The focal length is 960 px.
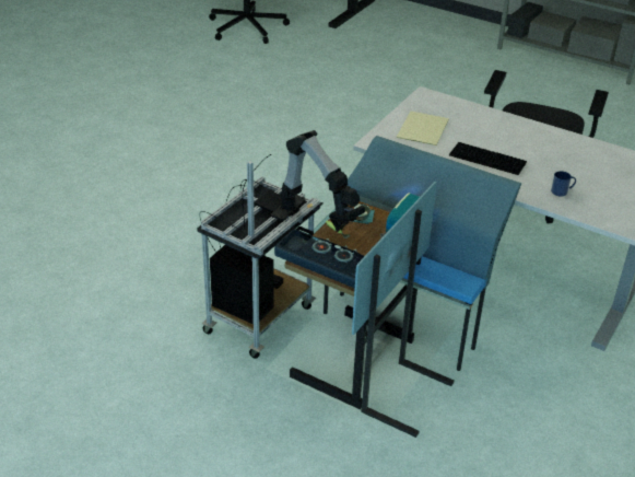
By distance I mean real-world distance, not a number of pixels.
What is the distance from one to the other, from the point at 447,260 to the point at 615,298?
3.403 feet

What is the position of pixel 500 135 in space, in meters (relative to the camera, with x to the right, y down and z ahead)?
(0.940, -0.532, 4.965)

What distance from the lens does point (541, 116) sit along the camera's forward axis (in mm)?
5611

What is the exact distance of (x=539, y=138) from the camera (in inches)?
194.85

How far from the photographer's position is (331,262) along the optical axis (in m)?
4.065

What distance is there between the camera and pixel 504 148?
486.4 centimetres

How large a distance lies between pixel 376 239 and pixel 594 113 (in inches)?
67.40

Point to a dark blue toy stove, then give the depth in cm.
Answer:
(343, 264), 405.5 cm

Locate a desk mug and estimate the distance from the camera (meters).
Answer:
(563, 176), 4.546 meters

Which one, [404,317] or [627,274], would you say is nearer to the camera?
[404,317]

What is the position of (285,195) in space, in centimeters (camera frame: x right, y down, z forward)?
(-14.3, -19.5, 434.4)

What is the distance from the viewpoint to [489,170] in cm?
469.8

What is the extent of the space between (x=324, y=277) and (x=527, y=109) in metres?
2.211

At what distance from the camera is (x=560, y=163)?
4.763 meters

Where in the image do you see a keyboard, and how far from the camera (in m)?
(463, 154), 4.765 m

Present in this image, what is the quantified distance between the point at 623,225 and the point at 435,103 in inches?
51.84

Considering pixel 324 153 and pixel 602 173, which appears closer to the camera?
pixel 324 153

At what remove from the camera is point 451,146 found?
191.60 inches

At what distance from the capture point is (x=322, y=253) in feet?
13.488

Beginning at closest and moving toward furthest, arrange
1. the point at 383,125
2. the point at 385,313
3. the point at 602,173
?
the point at 385,313 < the point at 602,173 < the point at 383,125
